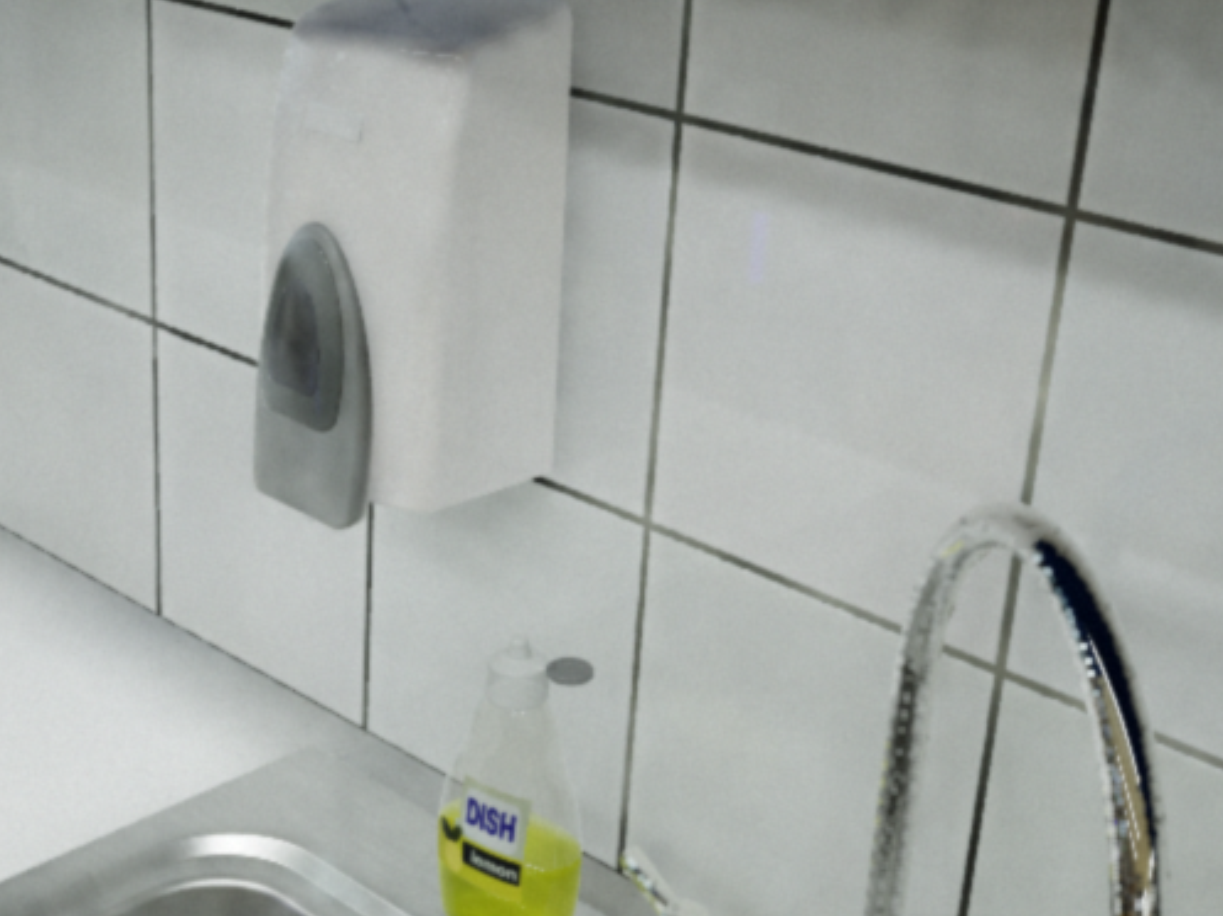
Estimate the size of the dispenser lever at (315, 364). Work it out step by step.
Real size: about 14.4 cm
Edge pixels: (309, 521), (321, 224)
Size in pixels = sqrt((321 - 309)^2 + (521 - 224)^2) = 297 px
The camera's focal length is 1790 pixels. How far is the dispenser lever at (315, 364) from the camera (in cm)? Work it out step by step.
Distance = focal length * real size / size in pixels = 1790 * 14.4 / 297 = 86.8 cm
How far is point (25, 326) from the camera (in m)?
1.206
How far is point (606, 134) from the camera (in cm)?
84.5
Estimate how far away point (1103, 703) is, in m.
0.517
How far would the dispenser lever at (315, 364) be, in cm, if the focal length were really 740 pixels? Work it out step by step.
Distance = focal length * real size / size in pixels = 740 * 14.4 / 297 = 35.9 cm
